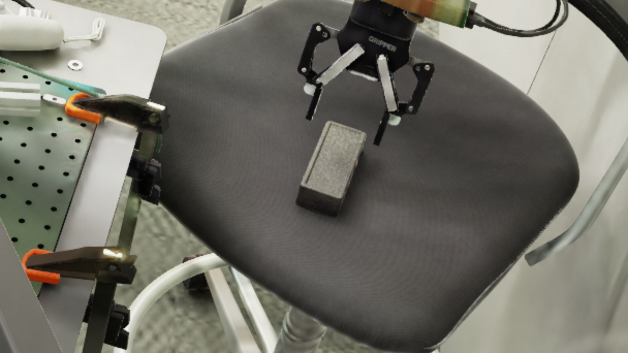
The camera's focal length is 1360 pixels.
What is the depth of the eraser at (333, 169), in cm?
154.1
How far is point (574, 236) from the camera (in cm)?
156.1
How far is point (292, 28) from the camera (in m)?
1.736
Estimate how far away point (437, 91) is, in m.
1.708
